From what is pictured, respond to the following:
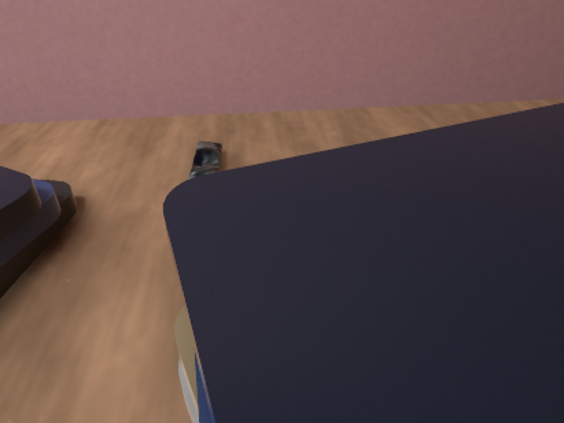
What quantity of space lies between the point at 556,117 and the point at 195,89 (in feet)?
0.501

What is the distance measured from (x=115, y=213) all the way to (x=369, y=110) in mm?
131

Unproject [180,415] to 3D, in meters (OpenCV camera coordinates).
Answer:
(-0.020, 0.040, 0.081)

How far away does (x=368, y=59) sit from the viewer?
190 mm

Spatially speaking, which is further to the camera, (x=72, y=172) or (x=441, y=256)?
(x=72, y=172)

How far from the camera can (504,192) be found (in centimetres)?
7.2

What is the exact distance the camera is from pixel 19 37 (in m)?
0.174

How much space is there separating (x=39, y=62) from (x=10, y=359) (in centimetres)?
15.8

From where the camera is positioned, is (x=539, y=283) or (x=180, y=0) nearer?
(x=539, y=283)

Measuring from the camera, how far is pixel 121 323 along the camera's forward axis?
0.316 feet

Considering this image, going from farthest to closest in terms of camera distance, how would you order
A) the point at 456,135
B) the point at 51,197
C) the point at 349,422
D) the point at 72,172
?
the point at 72,172
the point at 51,197
the point at 456,135
the point at 349,422

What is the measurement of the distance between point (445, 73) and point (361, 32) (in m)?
0.048

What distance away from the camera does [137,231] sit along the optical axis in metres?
0.123

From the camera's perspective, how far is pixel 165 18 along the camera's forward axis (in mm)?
173

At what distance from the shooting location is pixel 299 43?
18.3 centimetres

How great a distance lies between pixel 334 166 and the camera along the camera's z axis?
0.256 feet

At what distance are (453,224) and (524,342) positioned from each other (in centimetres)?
2.0

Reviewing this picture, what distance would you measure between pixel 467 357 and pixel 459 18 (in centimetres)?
17.9

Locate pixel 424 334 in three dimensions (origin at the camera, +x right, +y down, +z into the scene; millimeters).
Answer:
(16, 14, 49)

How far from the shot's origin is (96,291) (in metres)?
0.104

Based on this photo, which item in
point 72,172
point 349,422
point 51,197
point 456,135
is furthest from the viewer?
point 72,172

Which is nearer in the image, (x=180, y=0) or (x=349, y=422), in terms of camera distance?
(x=349, y=422)

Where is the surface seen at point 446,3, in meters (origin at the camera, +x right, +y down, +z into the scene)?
(0.074, -0.094, 0.175)
